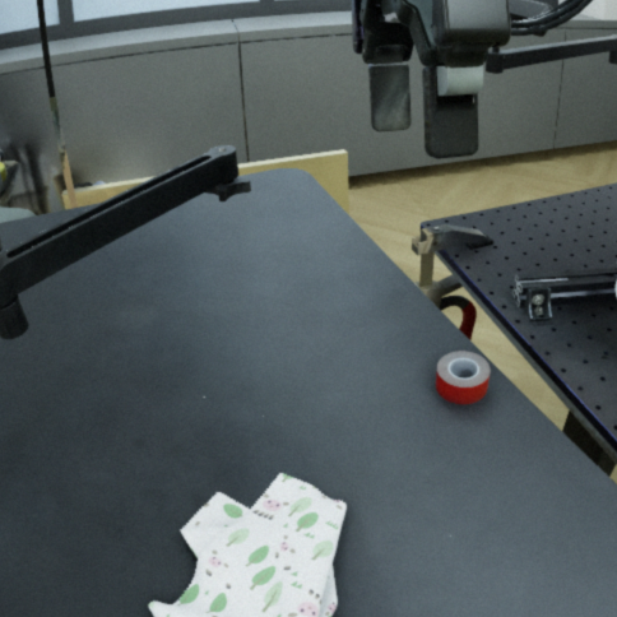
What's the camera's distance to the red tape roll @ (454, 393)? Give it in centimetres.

About 51.1 centimeters.

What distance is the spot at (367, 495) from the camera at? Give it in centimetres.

About 44.9 centimeters.

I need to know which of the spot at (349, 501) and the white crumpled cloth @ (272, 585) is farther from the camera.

The spot at (349, 501).

